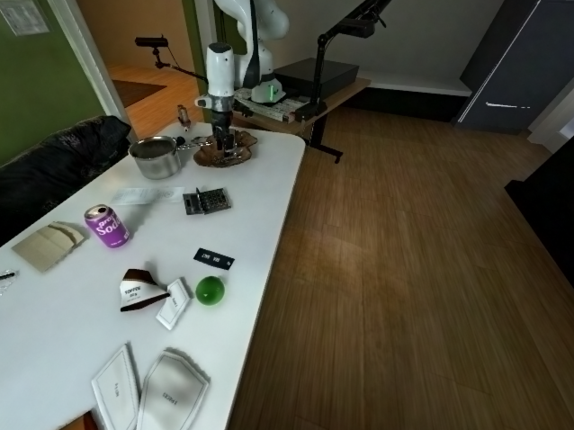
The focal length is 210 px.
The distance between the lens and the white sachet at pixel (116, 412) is 0.367 m.
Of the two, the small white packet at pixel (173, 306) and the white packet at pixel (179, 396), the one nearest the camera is the white packet.
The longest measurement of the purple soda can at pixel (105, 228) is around 0.130 m.
